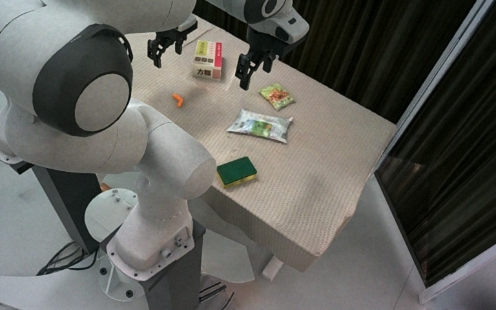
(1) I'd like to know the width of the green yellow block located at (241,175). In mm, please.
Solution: 72 millimeters.
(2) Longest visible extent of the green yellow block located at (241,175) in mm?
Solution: 112 millimeters.
